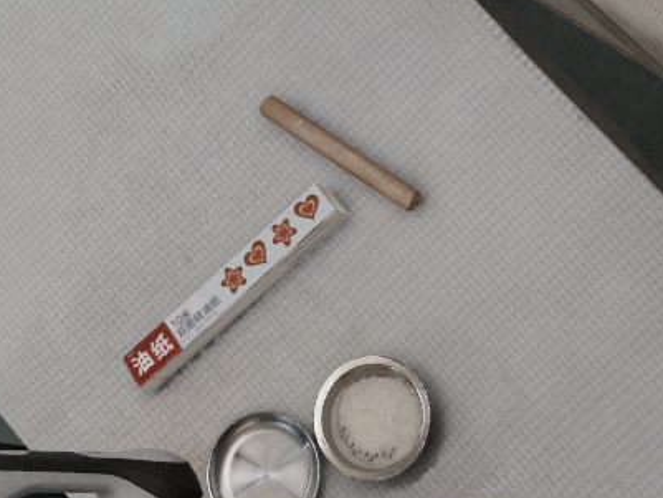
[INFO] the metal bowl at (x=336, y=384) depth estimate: 2.51 m
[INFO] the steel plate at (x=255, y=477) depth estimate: 2.57 m
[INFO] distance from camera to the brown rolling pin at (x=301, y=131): 2.58 m
